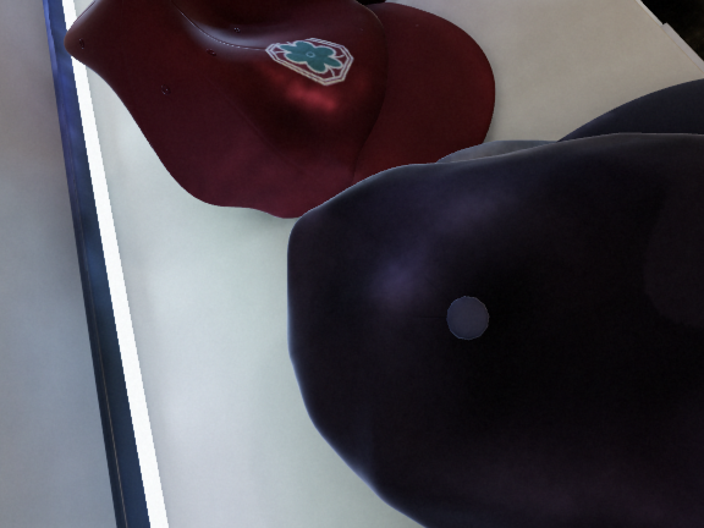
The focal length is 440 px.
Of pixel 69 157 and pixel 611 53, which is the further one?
pixel 69 157

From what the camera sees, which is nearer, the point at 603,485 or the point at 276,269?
the point at 603,485

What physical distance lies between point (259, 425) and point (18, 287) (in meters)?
0.156

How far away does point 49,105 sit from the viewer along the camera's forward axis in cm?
36.0

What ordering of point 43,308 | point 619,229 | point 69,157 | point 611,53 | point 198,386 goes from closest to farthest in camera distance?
point 619,229, point 611,53, point 43,308, point 198,386, point 69,157

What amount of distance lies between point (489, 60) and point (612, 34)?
0.240 feet

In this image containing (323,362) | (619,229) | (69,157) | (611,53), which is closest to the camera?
(619,229)

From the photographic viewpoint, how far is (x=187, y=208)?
351mm

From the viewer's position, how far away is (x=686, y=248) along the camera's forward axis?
0.128m

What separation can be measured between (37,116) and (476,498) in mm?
381

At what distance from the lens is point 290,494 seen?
258mm

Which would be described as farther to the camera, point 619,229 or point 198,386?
point 198,386

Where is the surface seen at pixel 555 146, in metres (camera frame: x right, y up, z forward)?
(0.079, 0.045, 0.162)

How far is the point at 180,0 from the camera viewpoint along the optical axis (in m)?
0.255

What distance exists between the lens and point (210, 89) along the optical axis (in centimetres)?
23.8

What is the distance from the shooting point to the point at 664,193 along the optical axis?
0.426 feet

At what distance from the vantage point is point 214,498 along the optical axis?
10.92 inches

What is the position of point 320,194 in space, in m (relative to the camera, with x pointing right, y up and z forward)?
(-0.019, 0.045, 0.291)

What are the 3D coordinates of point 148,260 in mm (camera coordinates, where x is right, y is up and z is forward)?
(-152, 2, 353)

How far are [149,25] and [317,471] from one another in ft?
0.830

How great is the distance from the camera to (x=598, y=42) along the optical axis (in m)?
0.251

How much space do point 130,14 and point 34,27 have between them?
22.7cm

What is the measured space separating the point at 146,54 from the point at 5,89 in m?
0.163
